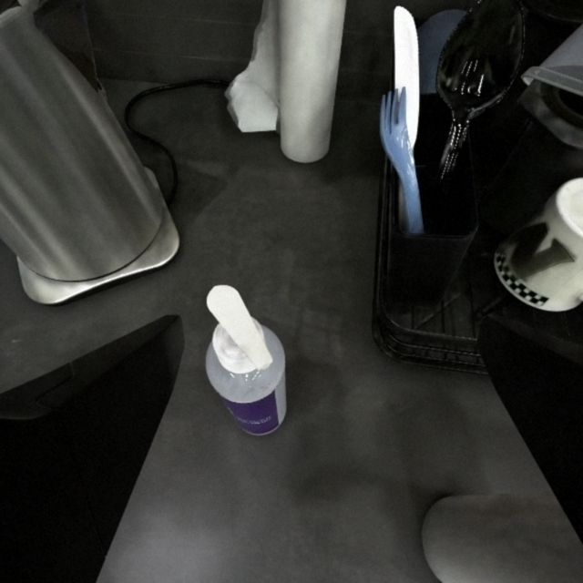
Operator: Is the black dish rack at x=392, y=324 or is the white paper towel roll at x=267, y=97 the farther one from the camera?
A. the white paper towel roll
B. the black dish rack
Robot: A
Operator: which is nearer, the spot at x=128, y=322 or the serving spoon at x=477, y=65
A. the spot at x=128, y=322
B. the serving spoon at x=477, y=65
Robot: B
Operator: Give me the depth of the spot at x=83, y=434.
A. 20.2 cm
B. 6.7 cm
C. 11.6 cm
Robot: B
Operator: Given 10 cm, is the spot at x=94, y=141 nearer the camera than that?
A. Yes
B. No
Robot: B
